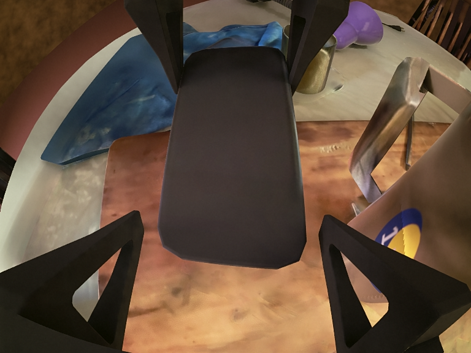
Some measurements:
In reality, the black phone is 7.6 cm wide.
A straight line from the black phone near 257,209 to the wooden chair near 451,41 would be 111.8 cm long.
For the wooden chair near 451,41 versus the black phone, closer to the camera is the black phone.
